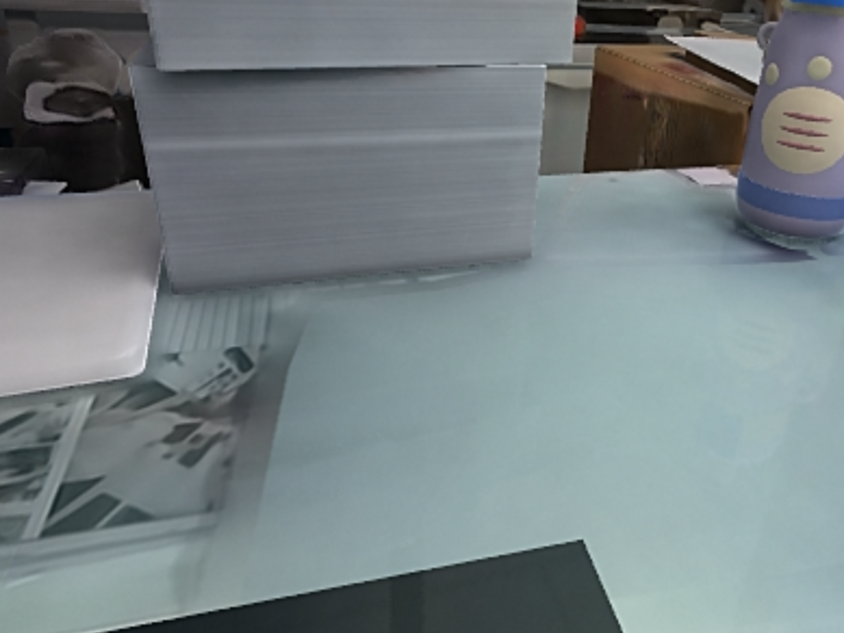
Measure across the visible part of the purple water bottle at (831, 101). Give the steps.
Real size ≈ 12.1 cm
Opposite edges: (812, 238), (843, 17)
Apparent size = sqrt((843 - 812)^2 + (238 - 17)^2) = 223 px
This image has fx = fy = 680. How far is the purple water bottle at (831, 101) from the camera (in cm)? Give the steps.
Depth = focal length * real size / apparent size = 680 * 12.1 / 223 = 36.9 cm
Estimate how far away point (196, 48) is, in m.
0.253
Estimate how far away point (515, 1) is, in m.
0.298
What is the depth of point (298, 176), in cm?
29.8
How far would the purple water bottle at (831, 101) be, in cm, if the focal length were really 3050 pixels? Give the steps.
Depth = focal length * real size / apparent size = 3050 * 12.1 / 223 = 165.5 cm
